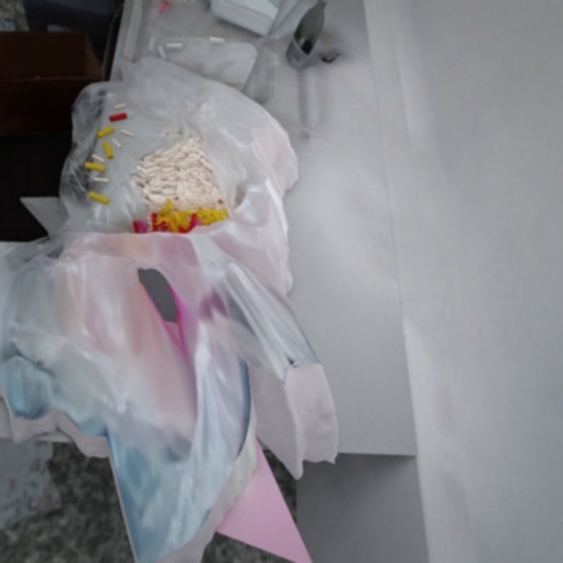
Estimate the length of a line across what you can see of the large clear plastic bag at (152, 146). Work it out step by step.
True span ≈ 55.9 cm
Edge pixels: (72, 143), (295, 153)
Apparent span = √((295 - 72)² + (153 - 143)²) = 223 px
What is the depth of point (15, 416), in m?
0.718
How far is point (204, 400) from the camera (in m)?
0.763
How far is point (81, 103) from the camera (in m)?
1.060
